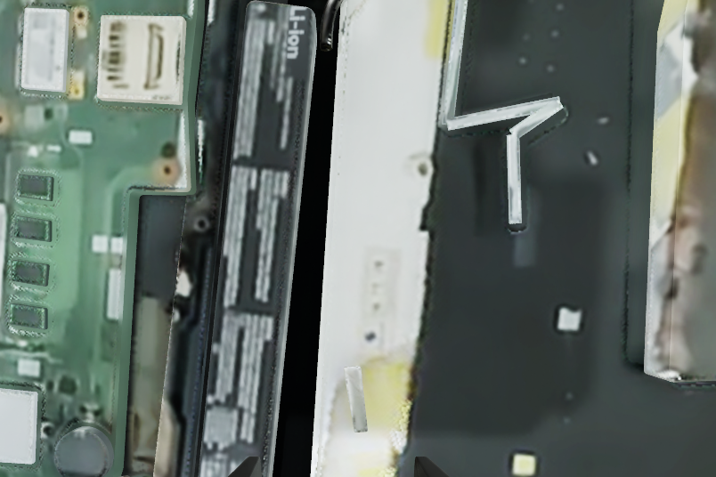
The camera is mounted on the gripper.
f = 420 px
Input: From where the fingers are now, what move reaches the small metal bracket seen at [355, 375]? Give all three directions. Roughly is fine.
Output: right: 0.01m, up: 0.01m and forward: 0.03m
